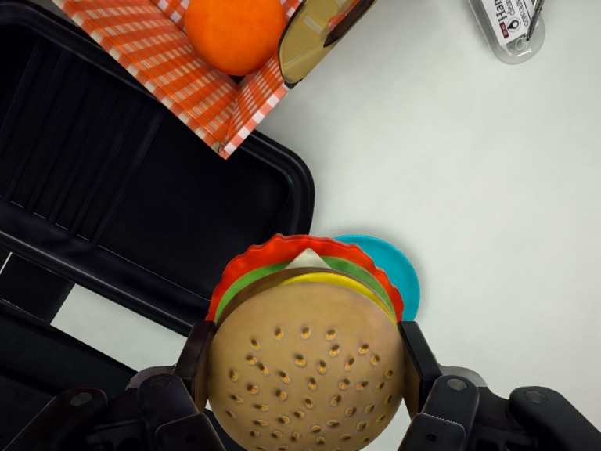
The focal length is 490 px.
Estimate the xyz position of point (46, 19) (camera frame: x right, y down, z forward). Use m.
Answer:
(-0.149, -0.121, 0.286)

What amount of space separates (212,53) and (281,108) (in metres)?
0.07

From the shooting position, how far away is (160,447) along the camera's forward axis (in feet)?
0.34

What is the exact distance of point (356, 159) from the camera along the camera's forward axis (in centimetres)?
34.2

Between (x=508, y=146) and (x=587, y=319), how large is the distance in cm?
15.6

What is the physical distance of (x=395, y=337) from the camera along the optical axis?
0.519 ft

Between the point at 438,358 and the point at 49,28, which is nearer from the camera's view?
the point at 49,28

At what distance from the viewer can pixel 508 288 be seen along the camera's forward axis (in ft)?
1.22

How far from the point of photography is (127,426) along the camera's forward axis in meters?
0.12

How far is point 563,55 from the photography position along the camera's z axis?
0.32 metres

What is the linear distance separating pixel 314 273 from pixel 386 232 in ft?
0.68

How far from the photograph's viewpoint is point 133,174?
1.123ft

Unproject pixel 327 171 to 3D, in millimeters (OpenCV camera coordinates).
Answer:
(19, -38, 345)

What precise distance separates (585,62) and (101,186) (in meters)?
0.34

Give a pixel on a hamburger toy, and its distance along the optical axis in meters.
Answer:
[280, 369], 0.146 meters

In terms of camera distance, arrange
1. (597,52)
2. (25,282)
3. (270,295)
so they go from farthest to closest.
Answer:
(25,282), (597,52), (270,295)

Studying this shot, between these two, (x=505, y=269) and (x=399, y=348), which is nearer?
(x=399, y=348)

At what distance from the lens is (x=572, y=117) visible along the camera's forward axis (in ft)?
1.10
